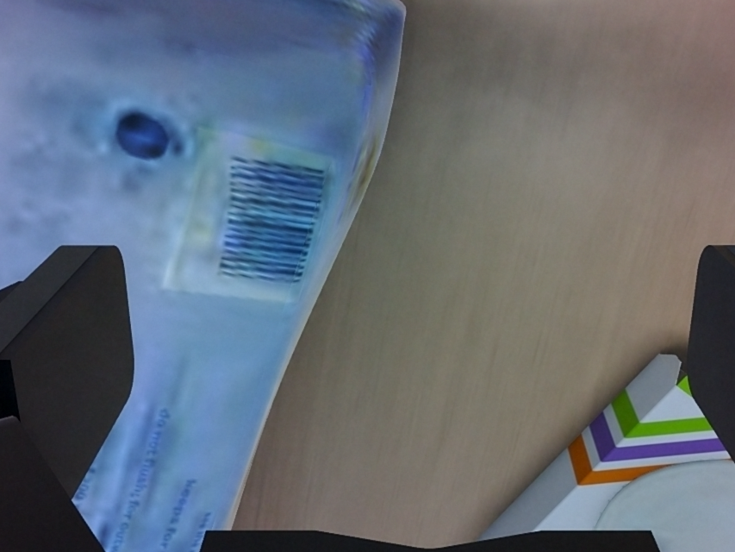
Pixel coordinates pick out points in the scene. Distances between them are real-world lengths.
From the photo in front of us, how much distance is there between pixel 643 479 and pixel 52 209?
19.6 cm

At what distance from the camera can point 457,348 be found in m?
0.307

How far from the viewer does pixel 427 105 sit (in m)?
0.278

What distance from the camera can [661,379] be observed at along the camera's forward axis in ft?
0.949

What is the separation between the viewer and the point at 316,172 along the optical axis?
0.625 feet

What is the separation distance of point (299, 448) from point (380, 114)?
0.486 feet

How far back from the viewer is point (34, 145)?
0.608 feet

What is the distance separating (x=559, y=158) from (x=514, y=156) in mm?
14

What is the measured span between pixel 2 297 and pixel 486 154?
0.192m

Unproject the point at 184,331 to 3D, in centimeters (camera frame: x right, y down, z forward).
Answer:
(-3.9, 1.2, 19.8)

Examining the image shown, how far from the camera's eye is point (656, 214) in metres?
0.287

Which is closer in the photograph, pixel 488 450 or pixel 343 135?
pixel 343 135

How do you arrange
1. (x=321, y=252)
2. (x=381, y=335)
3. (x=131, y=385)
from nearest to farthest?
(x=131, y=385)
(x=321, y=252)
(x=381, y=335)

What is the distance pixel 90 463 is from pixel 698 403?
0.078 metres

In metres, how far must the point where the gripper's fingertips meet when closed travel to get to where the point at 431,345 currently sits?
0.180

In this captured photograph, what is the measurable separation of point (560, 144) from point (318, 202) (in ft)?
0.376

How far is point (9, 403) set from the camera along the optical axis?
9.0 cm

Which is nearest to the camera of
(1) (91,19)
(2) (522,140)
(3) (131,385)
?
(3) (131,385)

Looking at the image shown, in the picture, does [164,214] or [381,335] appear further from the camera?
[381,335]

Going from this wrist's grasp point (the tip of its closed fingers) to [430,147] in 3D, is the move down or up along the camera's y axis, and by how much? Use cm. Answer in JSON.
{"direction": "up", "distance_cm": 4.3}

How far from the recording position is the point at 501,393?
31.2 centimetres

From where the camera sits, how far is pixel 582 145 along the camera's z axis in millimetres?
280

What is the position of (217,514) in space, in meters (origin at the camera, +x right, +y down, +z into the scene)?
(-0.035, 0.056, 0.218)

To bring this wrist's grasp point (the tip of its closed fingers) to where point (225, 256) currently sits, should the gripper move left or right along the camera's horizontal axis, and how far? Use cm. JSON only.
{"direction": "left", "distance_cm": 3.5}

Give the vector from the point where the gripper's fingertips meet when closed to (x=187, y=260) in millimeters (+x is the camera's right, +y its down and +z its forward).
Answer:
(-43, -7, 64)

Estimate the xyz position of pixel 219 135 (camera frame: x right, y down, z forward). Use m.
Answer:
(-0.030, -0.028, 0.187)

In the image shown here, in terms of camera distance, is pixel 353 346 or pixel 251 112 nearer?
pixel 251 112
